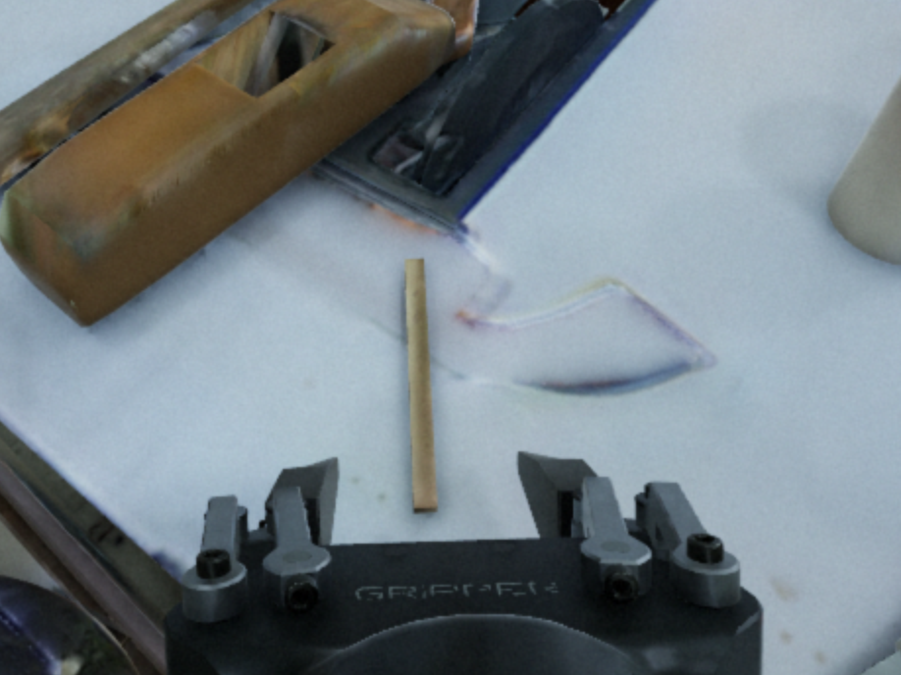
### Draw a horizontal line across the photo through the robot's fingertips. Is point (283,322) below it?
No.

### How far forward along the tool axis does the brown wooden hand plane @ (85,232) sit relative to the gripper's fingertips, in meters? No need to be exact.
That'd be 0.05 m.

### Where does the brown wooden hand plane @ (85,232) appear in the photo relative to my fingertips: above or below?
The brown wooden hand plane @ (85,232) appears above the fingertips in the photo.

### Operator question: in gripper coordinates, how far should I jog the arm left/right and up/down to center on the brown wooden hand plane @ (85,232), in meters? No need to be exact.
Go 0.13 m left and 0.07 m up.

